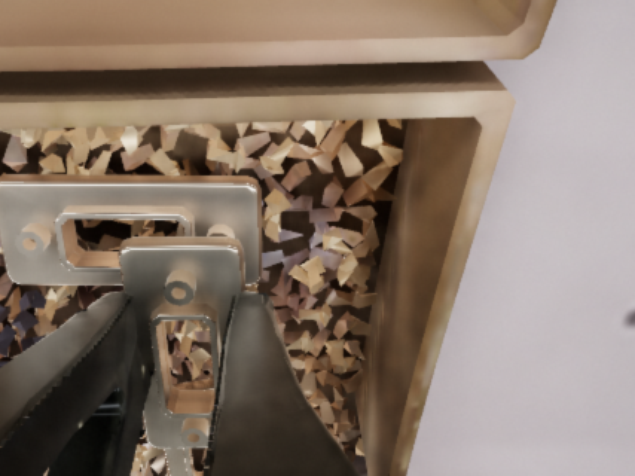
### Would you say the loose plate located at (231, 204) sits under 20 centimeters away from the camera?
yes

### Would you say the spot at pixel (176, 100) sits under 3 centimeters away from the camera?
no

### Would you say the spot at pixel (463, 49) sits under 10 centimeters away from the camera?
yes

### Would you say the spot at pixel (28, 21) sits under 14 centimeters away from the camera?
yes

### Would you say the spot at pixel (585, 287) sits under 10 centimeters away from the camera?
no

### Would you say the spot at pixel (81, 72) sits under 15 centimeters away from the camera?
yes

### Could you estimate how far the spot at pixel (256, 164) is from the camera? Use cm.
10.0 centimeters

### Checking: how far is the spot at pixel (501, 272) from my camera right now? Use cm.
12.5 centimeters

